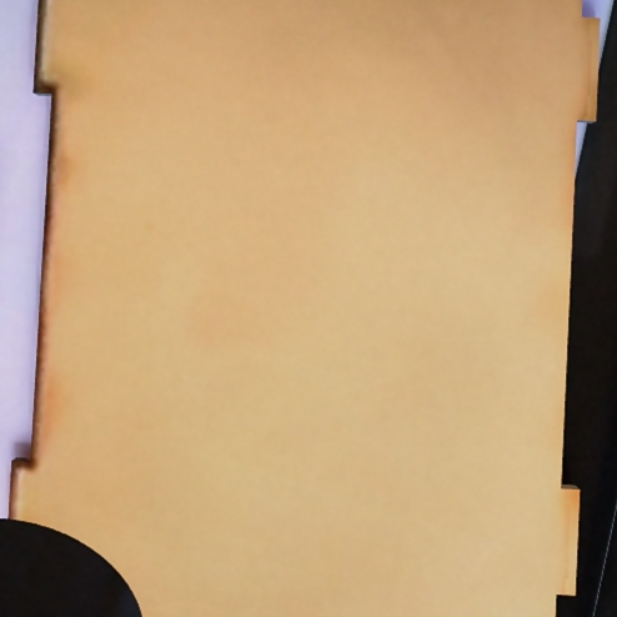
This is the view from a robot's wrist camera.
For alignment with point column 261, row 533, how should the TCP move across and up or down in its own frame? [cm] 0.2 left, then 3.6 down
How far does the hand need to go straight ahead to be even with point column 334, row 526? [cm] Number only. 0.9
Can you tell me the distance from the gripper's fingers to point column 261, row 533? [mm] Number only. 37
